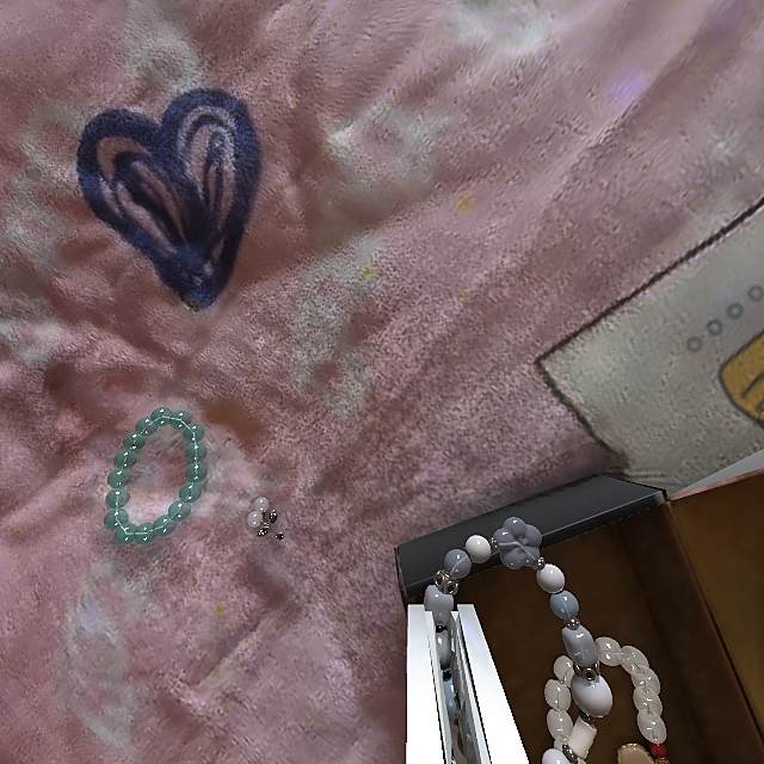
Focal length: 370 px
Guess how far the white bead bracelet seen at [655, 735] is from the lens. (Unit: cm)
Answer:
15.4 cm
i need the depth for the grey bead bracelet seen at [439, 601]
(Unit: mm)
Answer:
100 mm
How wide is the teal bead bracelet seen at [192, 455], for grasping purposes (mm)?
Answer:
52 mm
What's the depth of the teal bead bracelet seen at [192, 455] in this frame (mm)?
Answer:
202 mm
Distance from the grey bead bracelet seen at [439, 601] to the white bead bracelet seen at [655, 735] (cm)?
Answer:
14.4 cm
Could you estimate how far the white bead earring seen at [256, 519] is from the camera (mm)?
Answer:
194 mm
